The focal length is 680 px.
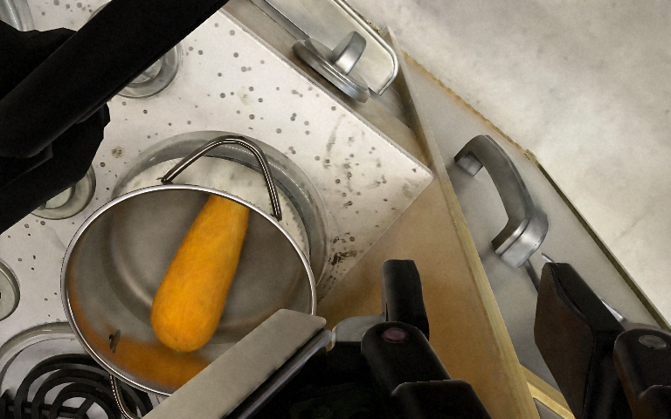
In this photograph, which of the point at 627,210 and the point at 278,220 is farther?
the point at 627,210

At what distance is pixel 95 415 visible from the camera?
1.548 ft

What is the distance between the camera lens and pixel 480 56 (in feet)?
3.07

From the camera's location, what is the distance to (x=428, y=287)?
1.042 ft

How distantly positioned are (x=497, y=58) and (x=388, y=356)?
0.88 meters

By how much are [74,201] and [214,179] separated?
4.64 inches

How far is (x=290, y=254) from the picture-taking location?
403 mm

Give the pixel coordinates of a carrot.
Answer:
[187,308]

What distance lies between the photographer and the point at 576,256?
1.821ft

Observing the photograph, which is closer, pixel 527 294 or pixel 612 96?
pixel 527 294

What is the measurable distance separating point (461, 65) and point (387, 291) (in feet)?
2.75

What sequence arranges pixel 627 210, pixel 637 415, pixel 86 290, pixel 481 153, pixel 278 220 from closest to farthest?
pixel 637 415
pixel 278 220
pixel 86 290
pixel 481 153
pixel 627 210

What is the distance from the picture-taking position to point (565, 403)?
247 mm

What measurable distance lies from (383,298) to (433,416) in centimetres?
7.0

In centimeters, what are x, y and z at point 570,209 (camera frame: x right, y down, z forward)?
(27.2, 0.1, 79.0)

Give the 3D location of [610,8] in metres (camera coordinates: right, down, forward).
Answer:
(0.366, -0.268, 0.909)

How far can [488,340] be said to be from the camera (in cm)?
24.9

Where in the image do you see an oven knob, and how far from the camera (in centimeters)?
[349,47], 40.8 centimeters

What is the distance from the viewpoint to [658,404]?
98 millimetres
